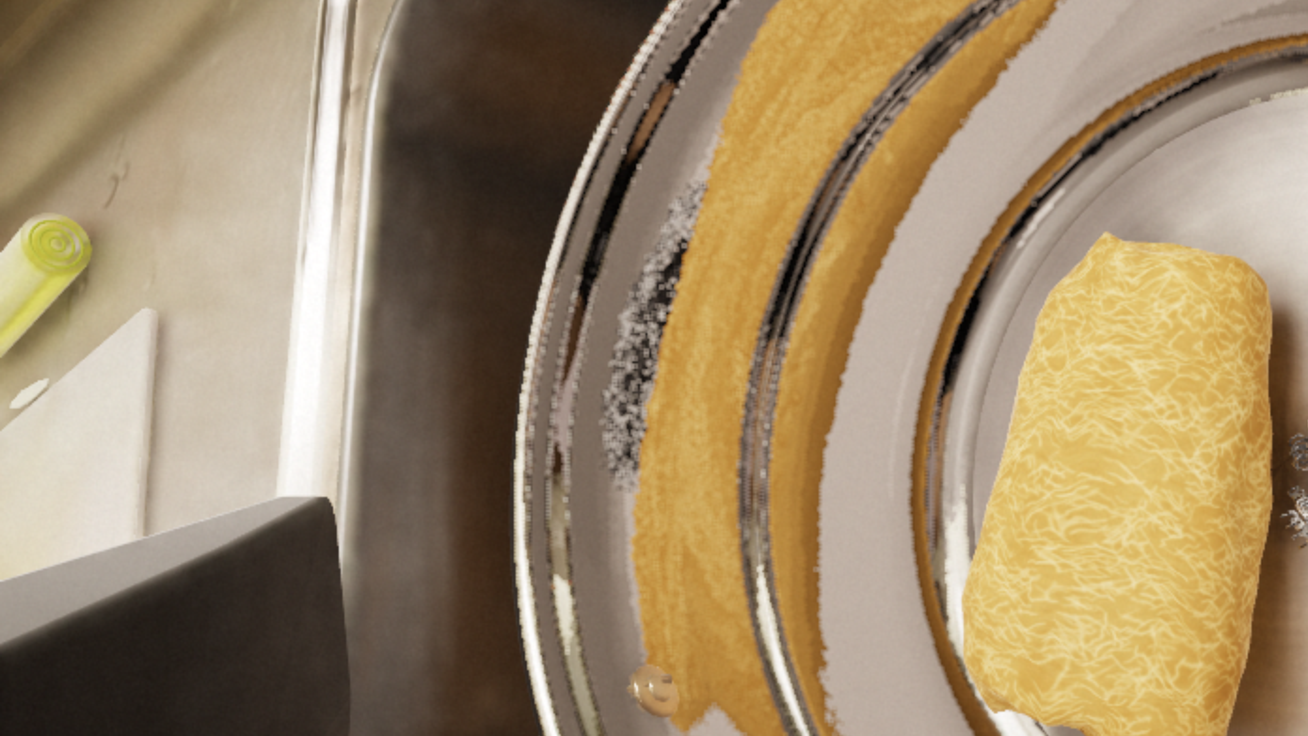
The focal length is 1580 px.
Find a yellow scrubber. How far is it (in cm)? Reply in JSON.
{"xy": [1113, 390], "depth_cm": 42.8}
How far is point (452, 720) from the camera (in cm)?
41.9
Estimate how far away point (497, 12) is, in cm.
49.3
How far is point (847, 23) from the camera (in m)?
0.455
